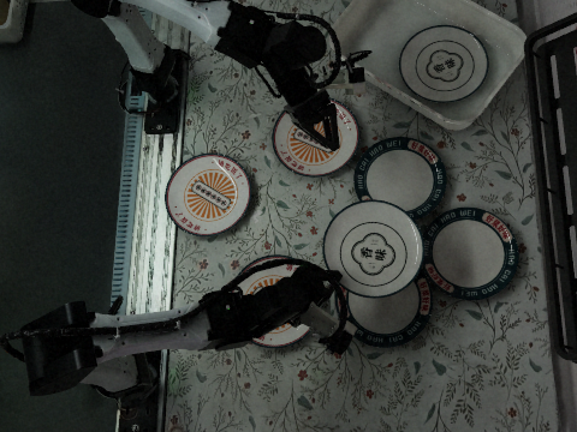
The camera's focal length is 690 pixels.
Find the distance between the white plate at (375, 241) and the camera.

Around 1.23 meters.

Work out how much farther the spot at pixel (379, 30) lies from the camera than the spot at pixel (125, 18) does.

It's 0.29 meters farther away.

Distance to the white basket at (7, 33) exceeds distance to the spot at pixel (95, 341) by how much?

The white basket at (7, 33) sits 0.61 meters further back.

